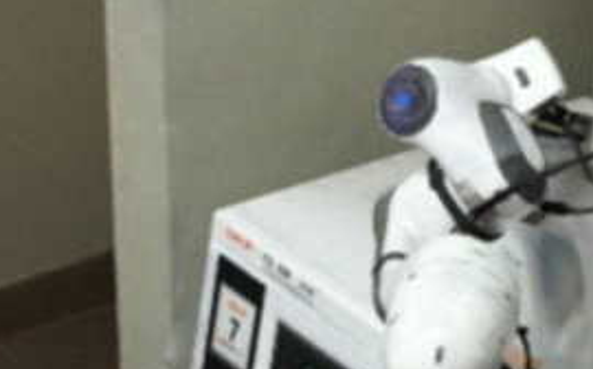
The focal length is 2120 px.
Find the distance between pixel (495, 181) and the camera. 196 cm
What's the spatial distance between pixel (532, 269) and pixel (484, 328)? 58 cm
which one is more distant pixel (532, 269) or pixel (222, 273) pixel (222, 273)
